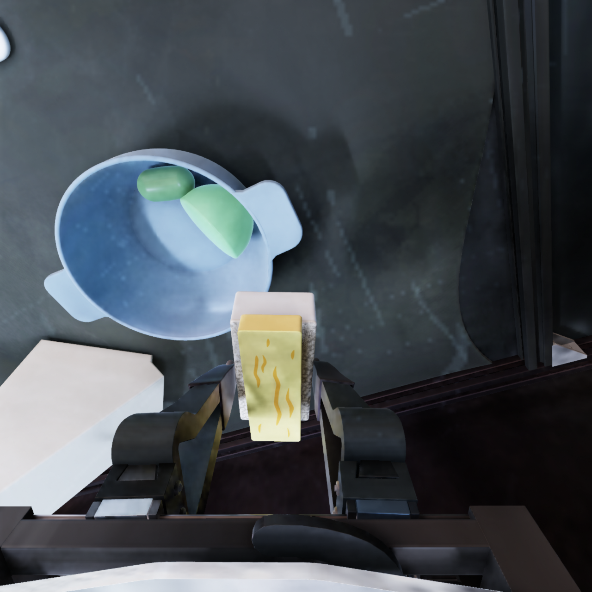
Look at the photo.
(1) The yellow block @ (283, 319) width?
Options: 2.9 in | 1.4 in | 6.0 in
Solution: 1.4 in
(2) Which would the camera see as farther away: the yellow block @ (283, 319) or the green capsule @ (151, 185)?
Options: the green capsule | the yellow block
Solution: the green capsule
